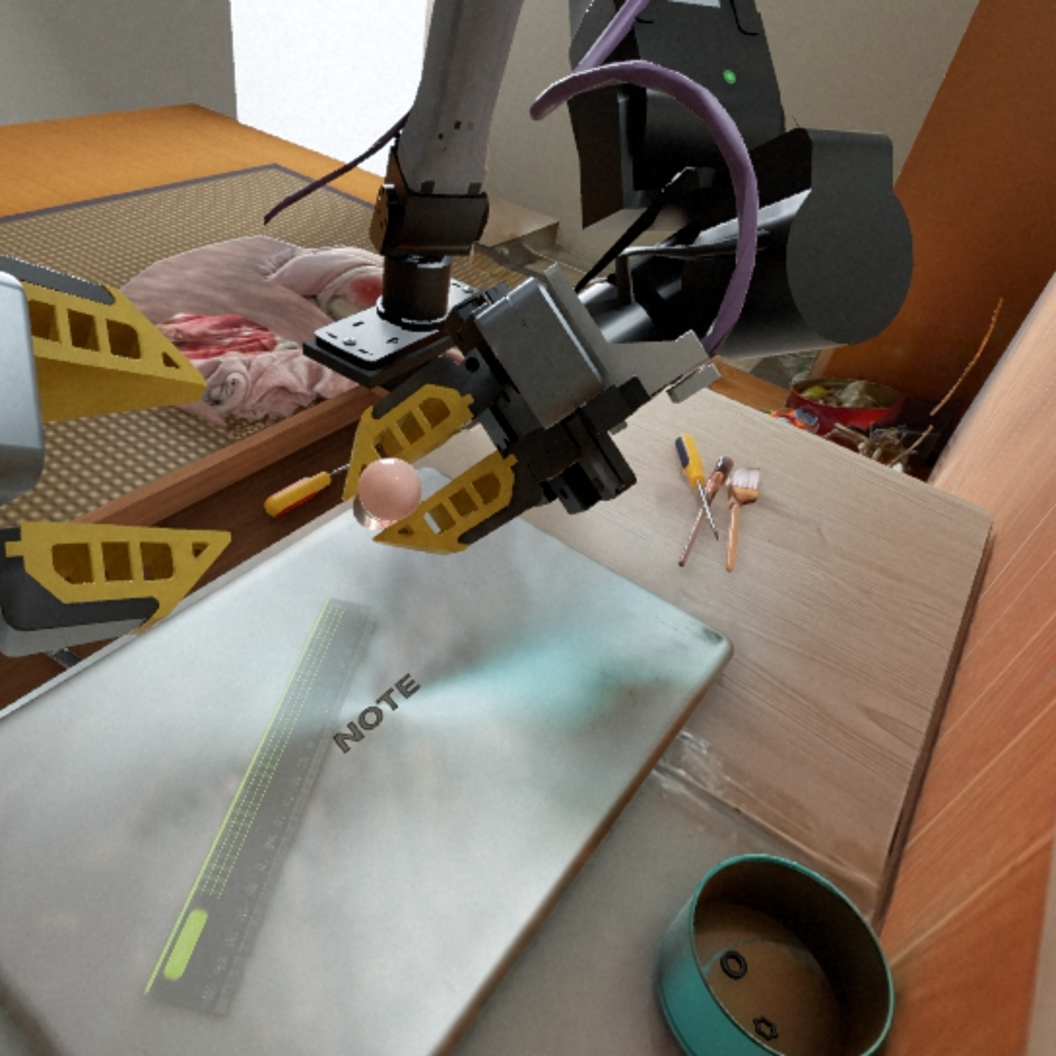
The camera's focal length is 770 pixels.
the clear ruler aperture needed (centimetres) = 3.1
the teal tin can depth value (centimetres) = 34.5
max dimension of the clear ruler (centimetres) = 20.4
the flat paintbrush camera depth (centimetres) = 62.1
